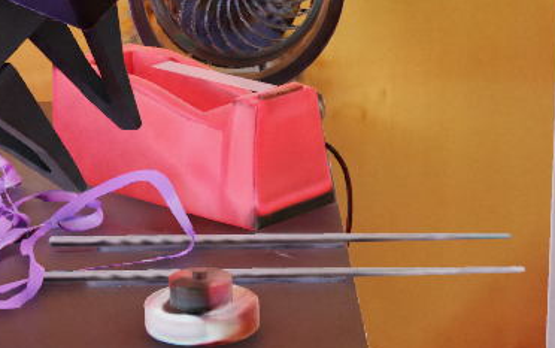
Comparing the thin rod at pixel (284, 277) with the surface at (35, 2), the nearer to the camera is the surface at (35, 2).
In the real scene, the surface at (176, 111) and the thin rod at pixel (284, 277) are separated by 134 millimetres, point to point.
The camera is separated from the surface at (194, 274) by 743 millimetres.
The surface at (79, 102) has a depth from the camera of 943 millimetres.
